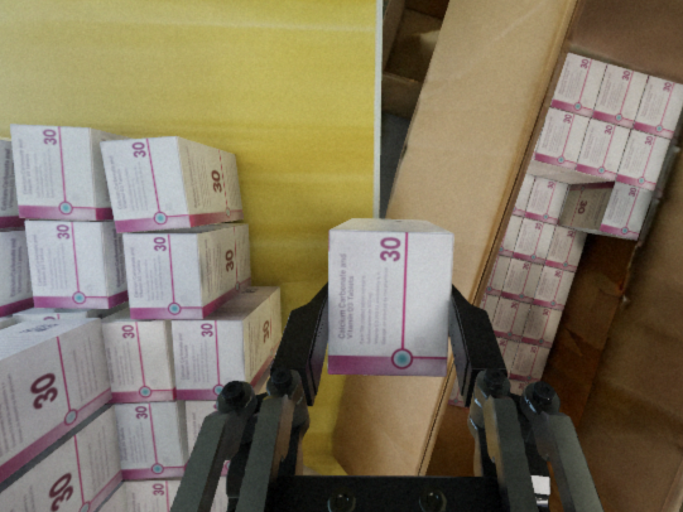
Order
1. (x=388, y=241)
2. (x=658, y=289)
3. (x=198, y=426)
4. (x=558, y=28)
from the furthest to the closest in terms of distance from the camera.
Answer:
(x=658, y=289) → (x=198, y=426) → (x=558, y=28) → (x=388, y=241)

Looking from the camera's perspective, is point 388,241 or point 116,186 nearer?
point 388,241

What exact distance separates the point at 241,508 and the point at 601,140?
462 mm

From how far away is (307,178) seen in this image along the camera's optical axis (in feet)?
1.08

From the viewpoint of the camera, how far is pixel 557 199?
0.45 meters

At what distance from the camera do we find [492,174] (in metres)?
0.24

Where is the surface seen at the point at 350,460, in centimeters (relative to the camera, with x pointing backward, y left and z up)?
(-34.5, -1.4, -20.0)

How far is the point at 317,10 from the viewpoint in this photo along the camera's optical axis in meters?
0.30

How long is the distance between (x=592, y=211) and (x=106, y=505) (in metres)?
0.54

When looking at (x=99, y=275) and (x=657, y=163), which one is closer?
(x=99, y=275)

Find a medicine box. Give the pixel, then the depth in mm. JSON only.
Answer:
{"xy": [405, 266], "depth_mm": 135}

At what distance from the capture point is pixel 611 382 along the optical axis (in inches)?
14.26

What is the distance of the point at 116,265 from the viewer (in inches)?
10.80

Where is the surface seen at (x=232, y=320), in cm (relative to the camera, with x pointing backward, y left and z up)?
(-26.1, 7.3, -4.6)

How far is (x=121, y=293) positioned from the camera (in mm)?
281

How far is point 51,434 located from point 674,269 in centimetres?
53.4

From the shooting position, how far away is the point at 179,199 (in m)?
0.25

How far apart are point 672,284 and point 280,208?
1.351 feet
